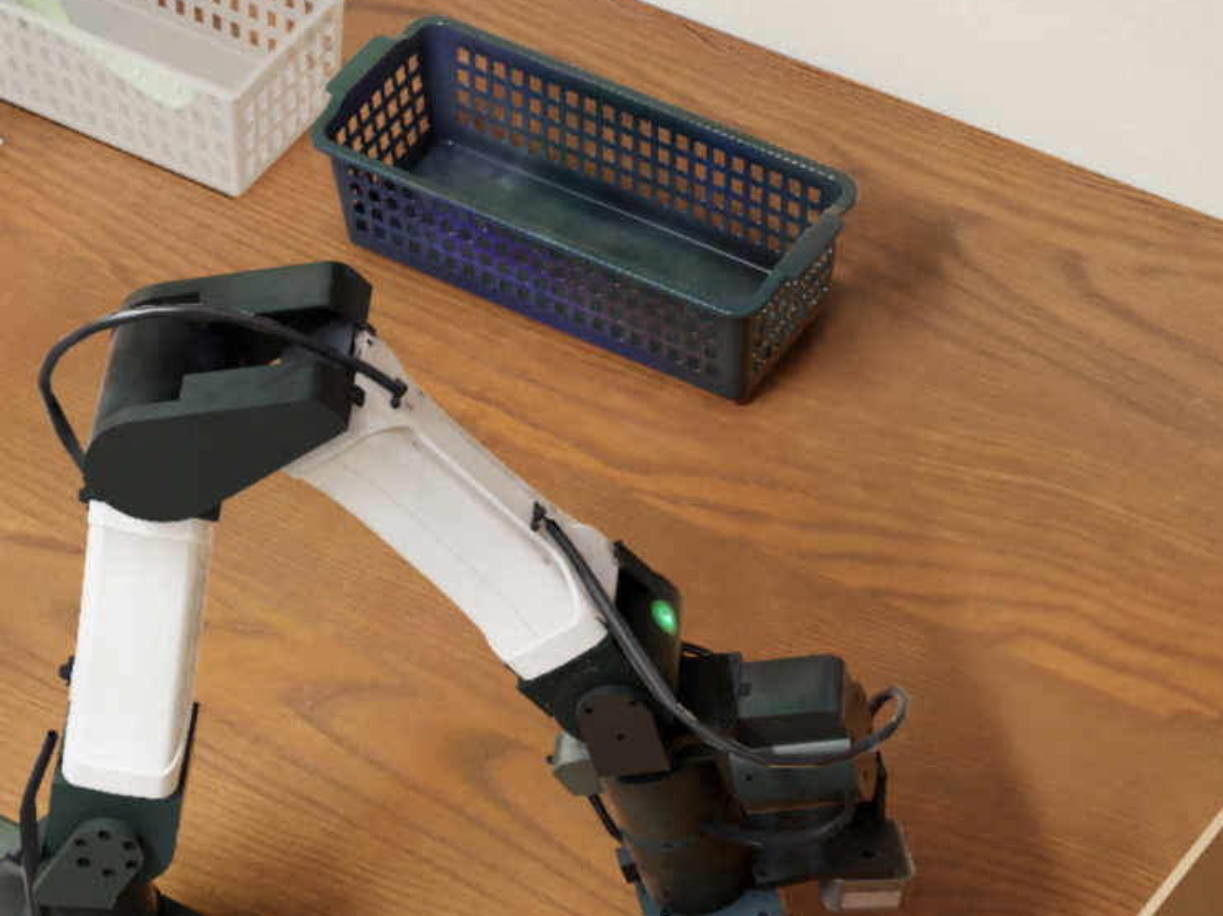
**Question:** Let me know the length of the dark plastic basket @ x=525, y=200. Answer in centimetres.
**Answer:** About 30 cm.

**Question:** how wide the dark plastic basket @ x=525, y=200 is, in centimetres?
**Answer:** About 14 cm.

